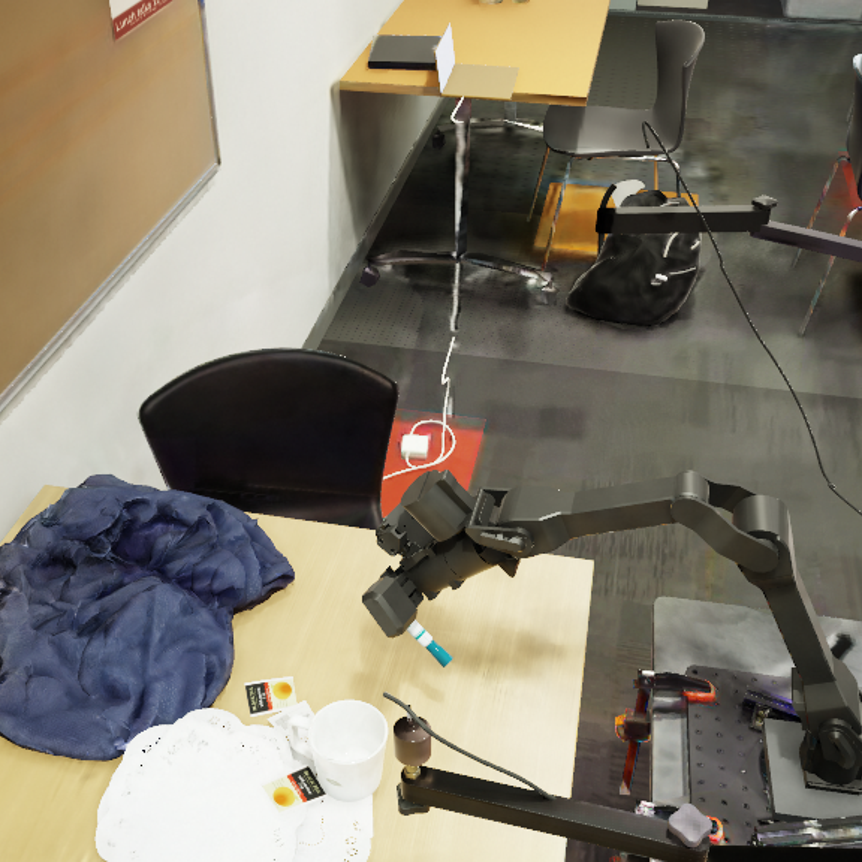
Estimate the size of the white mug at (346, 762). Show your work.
Actual size ≈ 12.0 cm
Edges: (329, 703), (358, 800)
Size in the image = √((358 − 329)² + (800 − 703)²) = 101 px
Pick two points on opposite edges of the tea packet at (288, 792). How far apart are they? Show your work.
Actual size ≈ 6.0 cm
Edges: (270, 800), (317, 780)
Size in the image = √((317 − 270)² + (800 − 780)²) = 51 px
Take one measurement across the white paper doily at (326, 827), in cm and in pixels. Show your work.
Actual size ≈ 8.8 cm
Edges: (297, 827), (372, 827)
Size in the image = 372 − 297 = 75 px
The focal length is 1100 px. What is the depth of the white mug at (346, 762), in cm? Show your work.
Depth = focal length × actual size ÷ size in the image = 1100 × 12.0 ÷ 101 = 130.7 cm
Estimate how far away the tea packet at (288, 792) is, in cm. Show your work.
Depth = focal length × actual size ÷ size in the image = 1100 × 6.0 ÷ 51 = 129.4 cm
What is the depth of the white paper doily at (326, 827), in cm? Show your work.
Depth = focal length × actual size ÷ size in the image = 1100 × 8.8 ÷ 75 = 129.1 cm
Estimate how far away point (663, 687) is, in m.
1.44
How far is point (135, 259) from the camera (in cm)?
211.9
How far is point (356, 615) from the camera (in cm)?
158.9
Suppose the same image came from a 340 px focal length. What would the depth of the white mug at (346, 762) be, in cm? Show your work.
Depth = focal length × actual size ÷ size in the image = 340 × 12.0 ÷ 101 = 40.4 cm
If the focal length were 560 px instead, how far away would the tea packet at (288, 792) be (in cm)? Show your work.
Depth = focal length × actual size ÷ size in the image = 560 × 6.0 ÷ 51 = 65.9 cm
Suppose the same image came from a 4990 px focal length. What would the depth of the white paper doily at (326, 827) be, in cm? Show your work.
Depth = focal length × actual size ÷ size in the image = 4990 × 8.8 ÷ 75 = 585.5 cm
